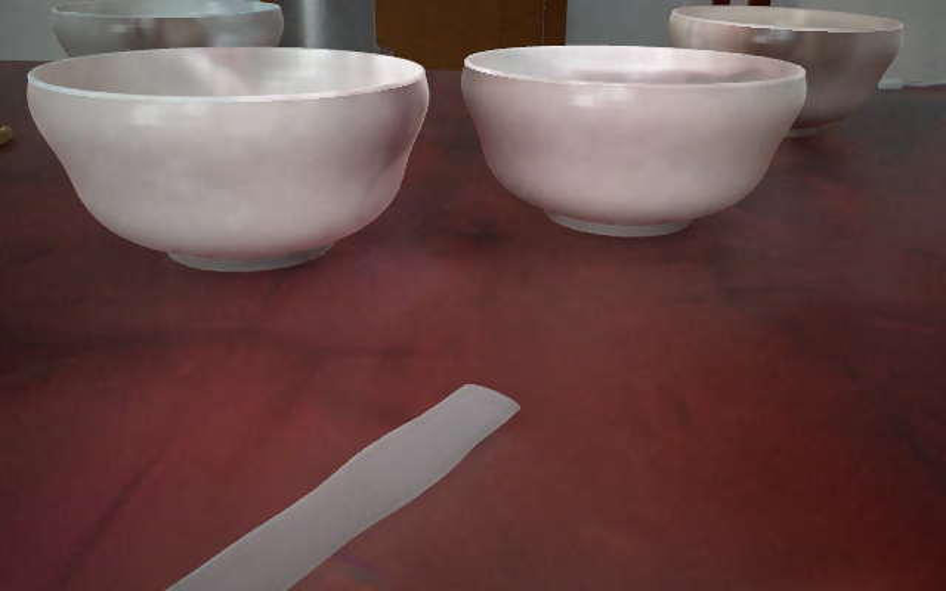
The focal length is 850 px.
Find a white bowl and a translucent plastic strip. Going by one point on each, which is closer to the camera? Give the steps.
White bowl: pixel (185, 147), depth ≈ 21.9 cm
Translucent plastic strip: pixel (349, 489), depth ≈ 15.4 cm
Comparison: 15.4 < 21.9
Closer: translucent plastic strip
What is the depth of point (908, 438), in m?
0.185
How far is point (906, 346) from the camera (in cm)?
22.7
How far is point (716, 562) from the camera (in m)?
0.147
